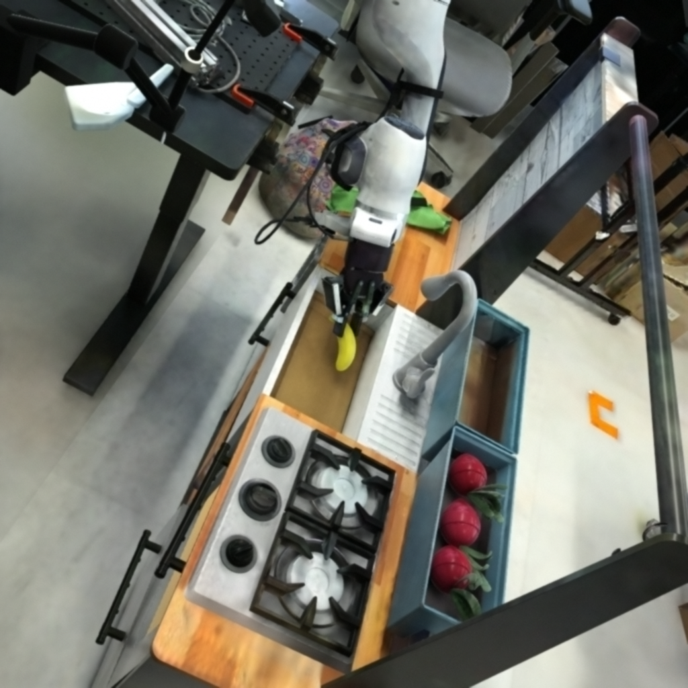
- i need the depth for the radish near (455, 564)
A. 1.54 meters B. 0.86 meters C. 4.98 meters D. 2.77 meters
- B.
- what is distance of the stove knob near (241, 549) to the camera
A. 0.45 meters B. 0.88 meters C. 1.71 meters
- B.
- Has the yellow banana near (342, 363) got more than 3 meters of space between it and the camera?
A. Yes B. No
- B.
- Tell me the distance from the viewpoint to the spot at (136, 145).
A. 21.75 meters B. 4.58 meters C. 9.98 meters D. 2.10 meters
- D.
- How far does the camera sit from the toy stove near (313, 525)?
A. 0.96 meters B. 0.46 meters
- A.
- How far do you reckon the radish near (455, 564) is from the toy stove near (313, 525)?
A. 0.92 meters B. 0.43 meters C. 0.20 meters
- C.
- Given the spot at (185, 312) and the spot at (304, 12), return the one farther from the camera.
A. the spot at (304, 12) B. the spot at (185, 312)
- B.
